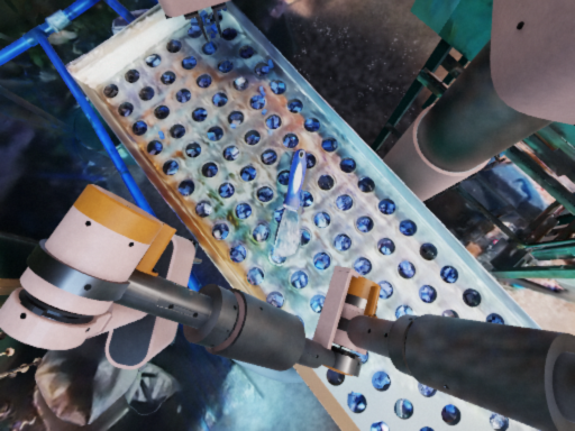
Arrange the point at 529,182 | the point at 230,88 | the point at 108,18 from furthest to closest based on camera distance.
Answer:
the point at 108,18 > the point at 529,182 > the point at 230,88

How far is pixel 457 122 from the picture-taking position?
1.712ft

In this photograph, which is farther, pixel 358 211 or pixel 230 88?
pixel 230 88

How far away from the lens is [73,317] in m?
0.192

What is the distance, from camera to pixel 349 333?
38.0cm

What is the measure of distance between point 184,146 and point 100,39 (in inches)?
59.68

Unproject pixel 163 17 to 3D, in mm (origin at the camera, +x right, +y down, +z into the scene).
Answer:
(-269, -429, 658)

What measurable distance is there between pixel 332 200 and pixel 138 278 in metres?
0.442

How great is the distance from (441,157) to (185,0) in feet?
1.839

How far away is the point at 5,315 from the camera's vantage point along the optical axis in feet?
0.574

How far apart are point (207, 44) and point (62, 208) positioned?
123.7 centimetres

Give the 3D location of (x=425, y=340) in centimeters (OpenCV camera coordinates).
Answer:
(12.2, 11.1, 27.0)

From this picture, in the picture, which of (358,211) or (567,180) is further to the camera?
(567,180)

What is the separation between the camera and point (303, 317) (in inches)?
22.21

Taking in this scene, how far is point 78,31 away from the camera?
64.98 inches

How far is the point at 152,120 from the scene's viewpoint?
646 millimetres

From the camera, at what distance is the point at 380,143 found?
1429 millimetres
